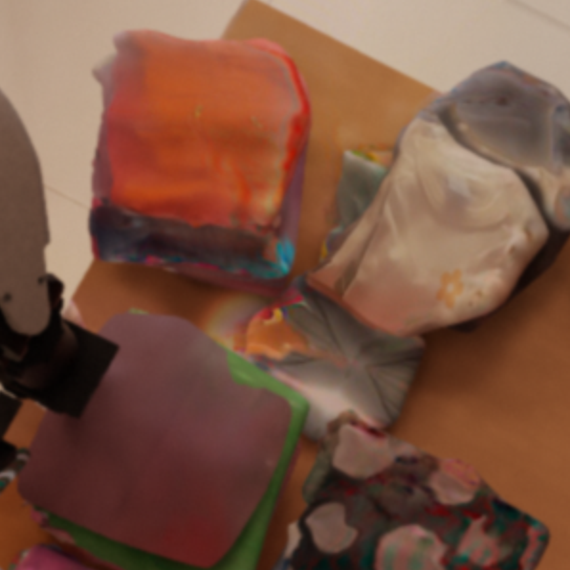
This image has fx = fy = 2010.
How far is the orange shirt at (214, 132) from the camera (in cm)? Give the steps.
True size ~ 18.7 cm
Edge pixels: (107, 120), (299, 143)
Size in the image = sqrt((299 - 107)**2 + (143 - 120)**2) = 193 px
Distance = focal length * true size / size in the image = 2010 * 18.7 / 193 = 194.8 cm
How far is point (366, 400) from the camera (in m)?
2.02
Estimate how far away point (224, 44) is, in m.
1.96
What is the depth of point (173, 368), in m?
1.70
